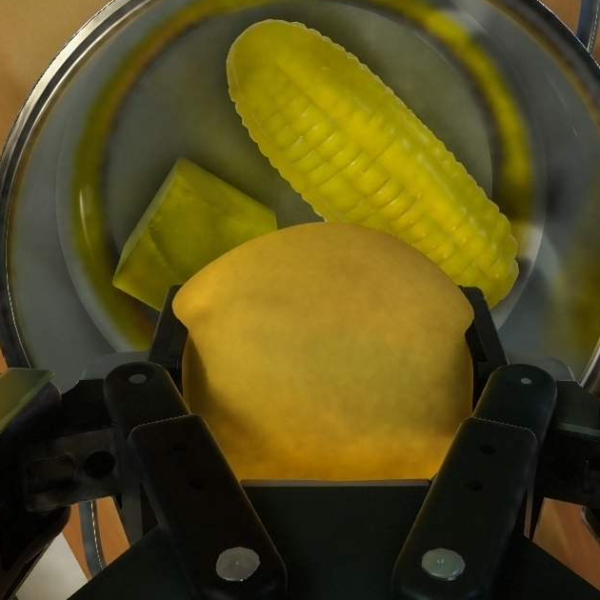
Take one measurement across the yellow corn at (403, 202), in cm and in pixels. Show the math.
Real span ≈ 8.8 cm
Edges: (240, 35), (498, 299)
Span in pixels = sqrt((498 - 240)^2 + (299 - 35)^2) = 369 px
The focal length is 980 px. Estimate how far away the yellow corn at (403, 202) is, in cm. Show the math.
Depth = focal length * real span / span in pixels = 980 * 8.8 / 369 = 23.4 cm
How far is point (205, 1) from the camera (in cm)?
23.9
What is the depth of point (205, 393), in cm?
18.7
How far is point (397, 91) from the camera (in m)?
0.251
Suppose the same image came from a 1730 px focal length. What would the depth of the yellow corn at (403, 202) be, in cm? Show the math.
Depth = focal length * real span / span in pixels = 1730 * 8.8 / 369 = 41.3 cm
